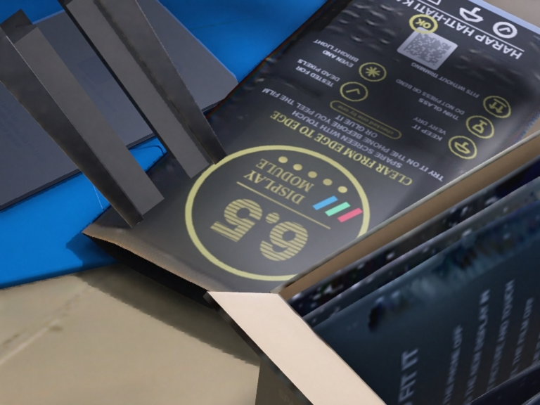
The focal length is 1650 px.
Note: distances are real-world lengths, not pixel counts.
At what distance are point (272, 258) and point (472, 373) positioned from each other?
0.088 meters

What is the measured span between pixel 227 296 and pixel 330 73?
0.221 m

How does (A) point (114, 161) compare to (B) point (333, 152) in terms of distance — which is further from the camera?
(B) point (333, 152)

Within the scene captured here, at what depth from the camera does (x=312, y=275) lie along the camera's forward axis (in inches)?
15.48

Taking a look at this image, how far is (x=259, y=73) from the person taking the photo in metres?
0.559

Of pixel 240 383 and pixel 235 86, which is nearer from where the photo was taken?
pixel 240 383

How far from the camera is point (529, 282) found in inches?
16.86

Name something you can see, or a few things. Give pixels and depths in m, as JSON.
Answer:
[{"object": "dark grey phone screen", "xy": [27, 195], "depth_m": 0.516}]

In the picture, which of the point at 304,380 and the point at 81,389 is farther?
the point at 81,389

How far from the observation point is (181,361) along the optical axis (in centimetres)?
48.7

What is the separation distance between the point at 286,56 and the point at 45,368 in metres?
0.147

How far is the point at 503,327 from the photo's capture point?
43.3 cm

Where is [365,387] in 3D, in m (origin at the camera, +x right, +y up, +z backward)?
(0.021, -0.041, -0.369)

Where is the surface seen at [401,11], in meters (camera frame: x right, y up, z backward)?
(0.047, 0.067, -0.581)

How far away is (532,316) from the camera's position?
1.446 ft

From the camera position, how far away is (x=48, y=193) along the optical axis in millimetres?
521

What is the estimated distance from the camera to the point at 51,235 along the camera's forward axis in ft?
1.672

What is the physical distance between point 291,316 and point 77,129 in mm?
92
